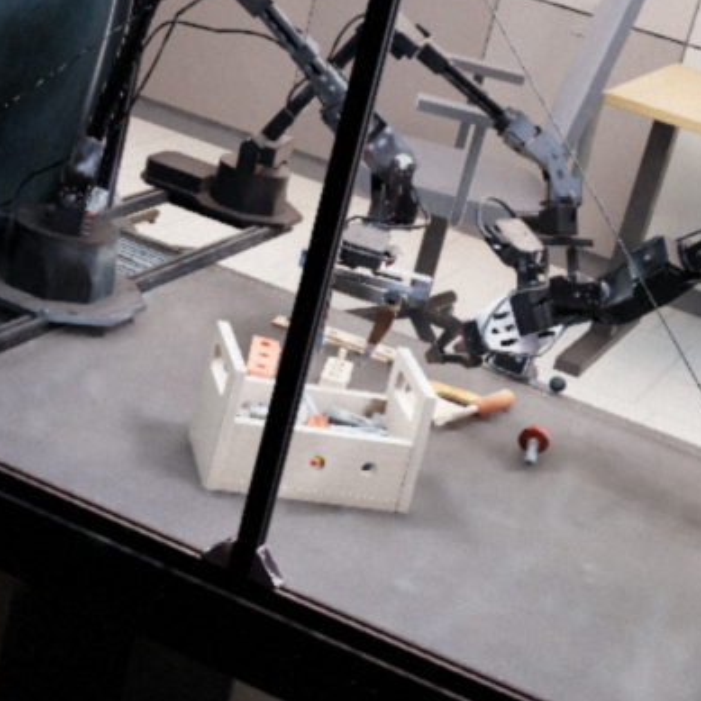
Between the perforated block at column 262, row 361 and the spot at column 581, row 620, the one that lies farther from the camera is the perforated block at column 262, row 361.
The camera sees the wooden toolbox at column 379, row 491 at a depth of 1.75 m.
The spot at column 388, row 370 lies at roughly 2.13 m from the camera.
